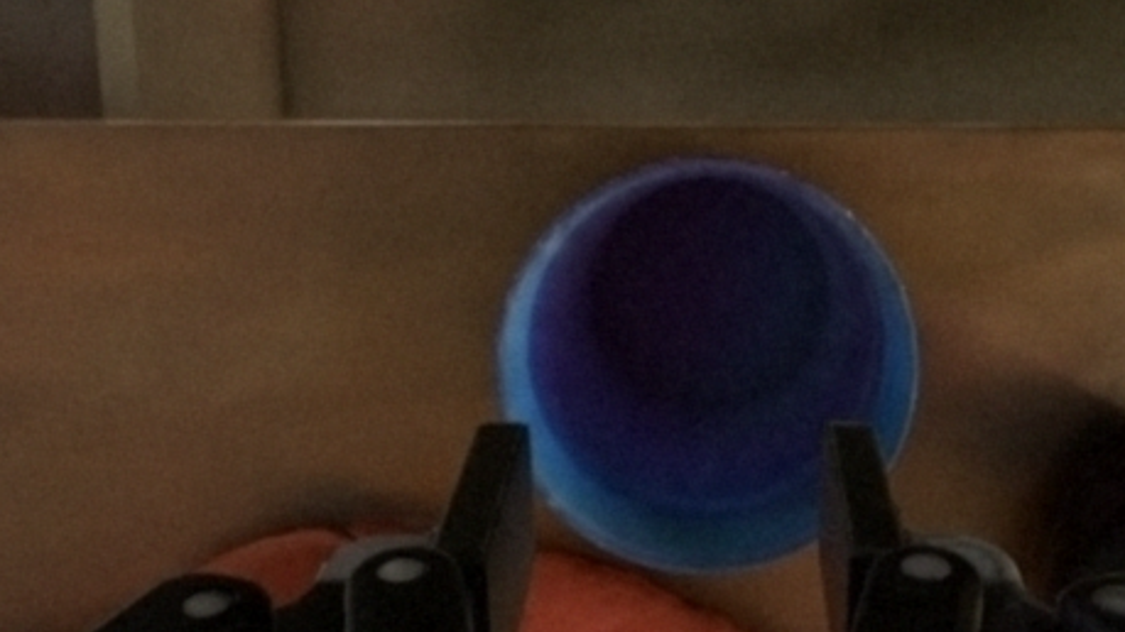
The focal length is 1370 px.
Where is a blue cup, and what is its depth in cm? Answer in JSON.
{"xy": [707, 434], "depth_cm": 31.2}
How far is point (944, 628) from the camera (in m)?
0.13
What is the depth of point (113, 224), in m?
0.35
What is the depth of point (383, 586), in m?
0.14
